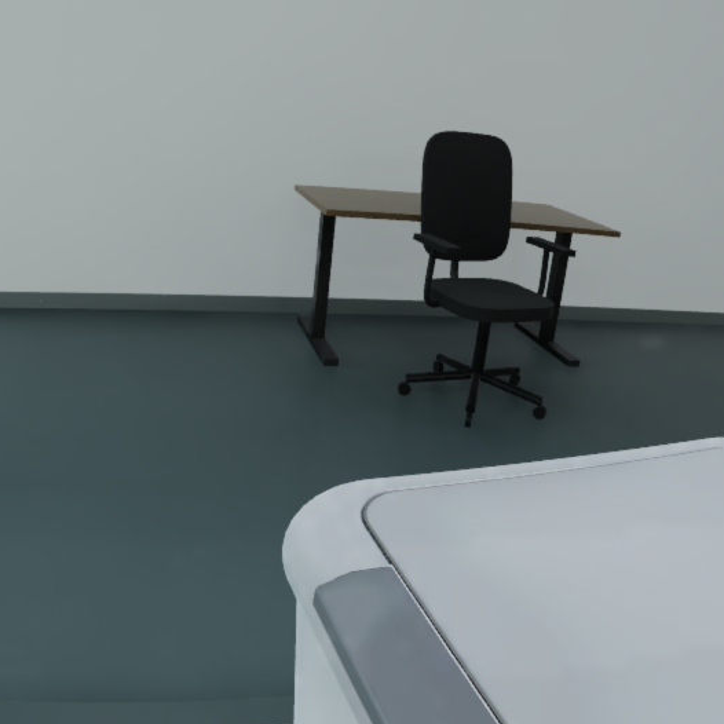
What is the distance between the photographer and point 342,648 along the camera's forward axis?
180 mm

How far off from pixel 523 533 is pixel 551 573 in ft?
0.071

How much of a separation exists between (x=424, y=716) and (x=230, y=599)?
1.780 m

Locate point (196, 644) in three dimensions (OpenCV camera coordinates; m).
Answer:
(-0.377, 0.664, 1.642)

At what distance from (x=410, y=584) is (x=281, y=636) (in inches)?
64.60

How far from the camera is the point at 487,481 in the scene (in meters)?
0.262

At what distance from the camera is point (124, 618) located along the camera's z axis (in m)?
1.684

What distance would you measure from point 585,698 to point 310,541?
94 millimetres

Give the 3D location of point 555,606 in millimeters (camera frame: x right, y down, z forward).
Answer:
(54, 67, 196)

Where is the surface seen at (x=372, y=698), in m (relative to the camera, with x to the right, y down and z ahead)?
(0.003, 0.078, 0.163)

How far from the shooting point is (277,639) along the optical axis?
170.4cm

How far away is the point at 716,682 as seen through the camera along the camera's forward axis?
0.551ft

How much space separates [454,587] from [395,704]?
4.8cm

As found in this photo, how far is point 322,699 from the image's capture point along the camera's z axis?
0.703 feet

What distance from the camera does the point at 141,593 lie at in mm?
1784

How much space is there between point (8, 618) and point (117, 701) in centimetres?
38.4

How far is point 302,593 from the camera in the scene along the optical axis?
0.686 ft

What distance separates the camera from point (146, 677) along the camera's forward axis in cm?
151.2
